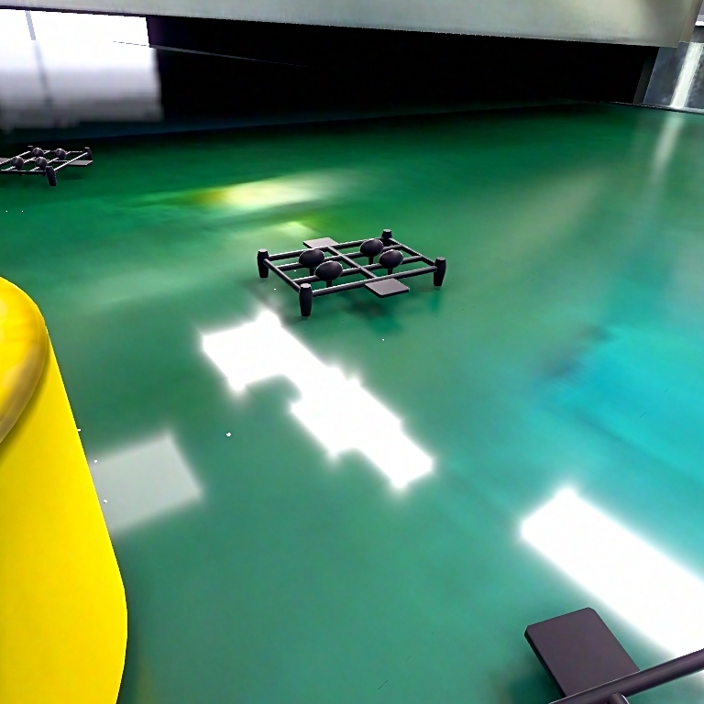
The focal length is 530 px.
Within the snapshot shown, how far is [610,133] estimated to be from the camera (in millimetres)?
608

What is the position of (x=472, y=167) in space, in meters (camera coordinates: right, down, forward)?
(0.095, -0.146, 0.422)

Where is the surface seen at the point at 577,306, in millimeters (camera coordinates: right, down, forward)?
(87, -18, 207)

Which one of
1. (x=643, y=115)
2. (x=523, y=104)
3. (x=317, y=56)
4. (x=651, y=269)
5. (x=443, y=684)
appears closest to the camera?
(x=443, y=684)

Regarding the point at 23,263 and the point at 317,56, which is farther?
the point at 317,56

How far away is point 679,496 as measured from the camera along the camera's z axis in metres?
0.122

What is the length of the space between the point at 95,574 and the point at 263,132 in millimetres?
521

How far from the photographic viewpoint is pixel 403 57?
1.219 m

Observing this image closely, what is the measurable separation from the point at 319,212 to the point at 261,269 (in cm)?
10.1

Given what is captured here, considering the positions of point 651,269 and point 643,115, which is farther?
point 643,115

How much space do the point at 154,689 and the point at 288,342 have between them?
0.356 ft

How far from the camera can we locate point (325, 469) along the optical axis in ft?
0.410

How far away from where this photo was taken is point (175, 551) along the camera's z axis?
0.104 meters

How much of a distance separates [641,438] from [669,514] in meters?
0.026

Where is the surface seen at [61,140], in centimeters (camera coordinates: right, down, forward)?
(-24.7, -18.0, 45.3)

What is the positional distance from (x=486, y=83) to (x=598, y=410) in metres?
1.101

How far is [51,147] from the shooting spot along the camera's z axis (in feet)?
1.406

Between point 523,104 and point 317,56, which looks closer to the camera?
point 523,104

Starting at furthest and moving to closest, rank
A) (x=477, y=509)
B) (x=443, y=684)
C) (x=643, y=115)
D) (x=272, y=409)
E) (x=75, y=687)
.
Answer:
(x=643, y=115) > (x=272, y=409) > (x=477, y=509) > (x=443, y=684) > (x=75, y=687)

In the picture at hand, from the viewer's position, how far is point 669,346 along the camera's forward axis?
182 mm

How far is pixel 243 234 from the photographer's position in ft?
0.869

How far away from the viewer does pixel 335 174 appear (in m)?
0.383

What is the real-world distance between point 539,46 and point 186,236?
966 mm
